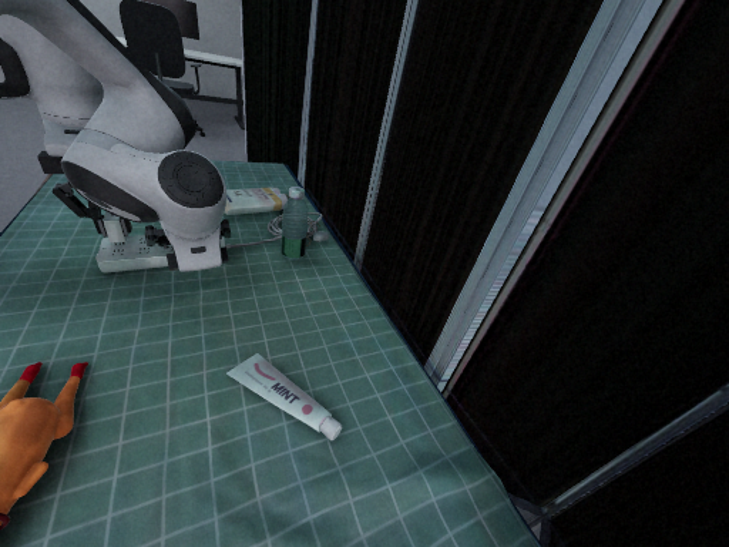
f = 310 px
**From where this photo was taken, how far away is the white toothpaste tube seen at (303, 405)?**
About 42.3 cm.

**Could you tell me how far apart the white toothpaste tube seen at (303, 405) and point (684, 198) really are?**
About 60.2 cm.

**How far is point (163, 363) to the clear plastic bottle seen at (296, 212)?**
About 37.2 cm.

**Depth to point (363, 416), please.**
About 45.0 cm.

**Checking: how far is point (514, 278) from my camera right now?**
About 56.5 cm.

**Could you estimate how far point (67, 96) is from the camera?**
About 43.8 cm.

